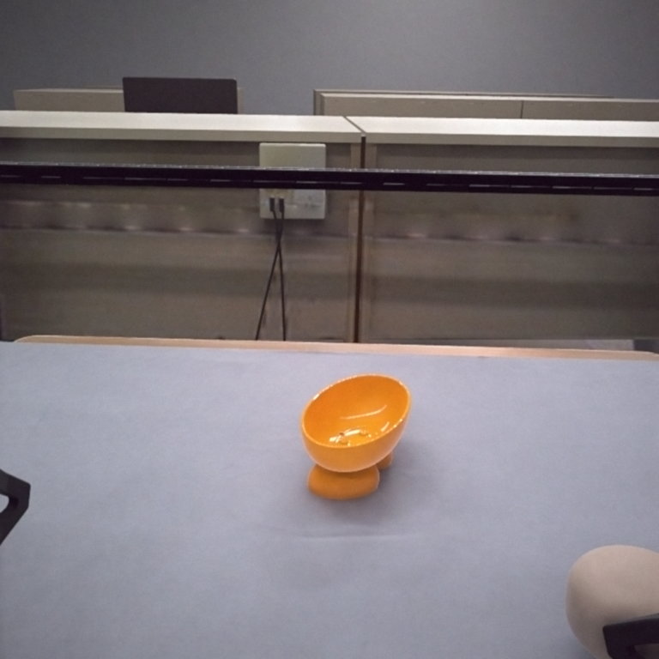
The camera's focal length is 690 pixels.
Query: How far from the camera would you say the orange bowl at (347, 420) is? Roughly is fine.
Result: 57 centimeters
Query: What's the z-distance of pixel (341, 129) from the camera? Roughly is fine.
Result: 171 centimeters
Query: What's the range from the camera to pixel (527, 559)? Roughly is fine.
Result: 45 centimeters
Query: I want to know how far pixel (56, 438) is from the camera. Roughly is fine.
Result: 59 centimeters
